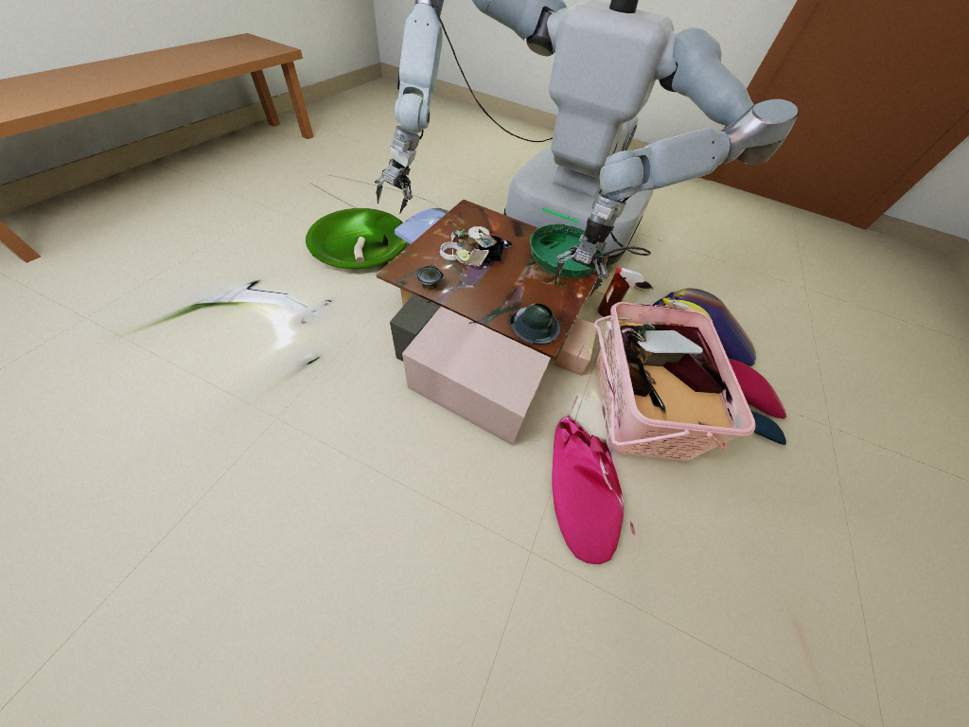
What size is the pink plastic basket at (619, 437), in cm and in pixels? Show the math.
Real size ≈ 47.0 cm
Opposite edges: (662, 305), (685, 460)
Size in pixels = sqrt((685 - 662)^2 + (460 - 305)^2) = 157 px
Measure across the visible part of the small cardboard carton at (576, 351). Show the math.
Real size ≈ 19.6 cm
Opposite edges: (568, 371), (590, 321)
Size in pixels = sqrt((590 - 568)^2 + (371 - 321)^2) = 55 px
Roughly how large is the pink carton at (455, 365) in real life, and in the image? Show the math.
Real size ≈ 37.7 cm
Opposite edges: (409, 344), (531, 401)
Size in pixels = sqrt((531 - 409)^2 + (401 - 344)^2) = 135 px
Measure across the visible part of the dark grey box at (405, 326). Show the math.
Real size ≈ 17.9 cm
Opposite edges: (393, 345), (425, 299)
Size in pixels = sqrt((425 - 393)^2 + (345 - 299)^2) = 56 px
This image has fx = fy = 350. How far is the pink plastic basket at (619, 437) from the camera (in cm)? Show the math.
Distance from the camera = focal length * real size / size in pixels = 350 * 47.0 / 157 = 104.8 cm
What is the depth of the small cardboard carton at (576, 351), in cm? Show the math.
Distance from the camera = focal length * real size / size in pixels = 350 * 19.6 / 55 = 124.7 cm
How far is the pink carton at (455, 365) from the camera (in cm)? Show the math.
Distance from the camera = focal length * real size / size in pixels = 350 * 37.7 / 135 = 97.7 cm
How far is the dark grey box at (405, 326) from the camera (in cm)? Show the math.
Distance from the camera = focal length * real size / size in pixels = 350 * 17.9 / 56 = 111.9 cm
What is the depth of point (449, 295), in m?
1.120
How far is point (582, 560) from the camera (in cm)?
86.5
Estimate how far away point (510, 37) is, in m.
2.211
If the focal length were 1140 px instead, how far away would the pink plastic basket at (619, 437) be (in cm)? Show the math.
Distance from the camera = focal length * real size / size in pixels = 1140 * 47.0 / 157 = 341.3 cm
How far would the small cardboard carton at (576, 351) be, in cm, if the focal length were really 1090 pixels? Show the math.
Distance from the camera = focal length * real size / size in pixels = 1090 * 19.6 / 55 = 388.4 cm
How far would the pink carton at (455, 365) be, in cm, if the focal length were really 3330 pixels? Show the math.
Distance from the camera = focal length * real size / size in pixels = 3330 * 37.7 / 135 = 929.9 cm
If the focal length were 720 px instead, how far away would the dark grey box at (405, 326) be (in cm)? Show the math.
Distance from the camera = focal length * real size / size in pixels = 720 * 17.9 / 56 = 230.1 cm
